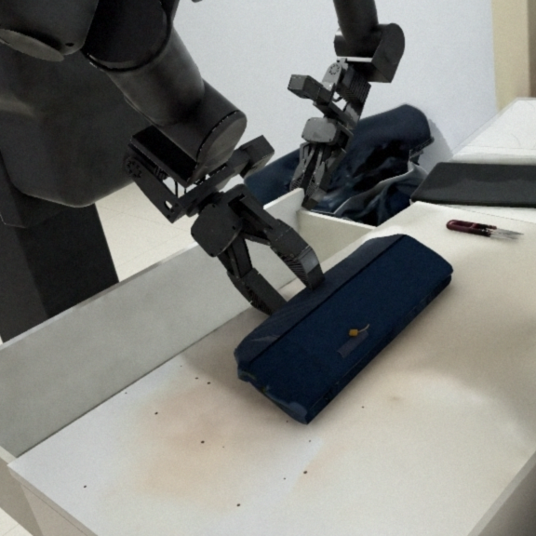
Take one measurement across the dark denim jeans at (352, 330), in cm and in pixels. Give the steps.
True size ~ 10.7 cm
Edges: (313, 290), (377, 355)
Apparent size = sqrt((377 - 313)**2 + (355 - 290)**2) = 91 px
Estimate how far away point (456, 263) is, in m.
1.011
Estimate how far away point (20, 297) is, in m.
1.188
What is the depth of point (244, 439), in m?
0.741
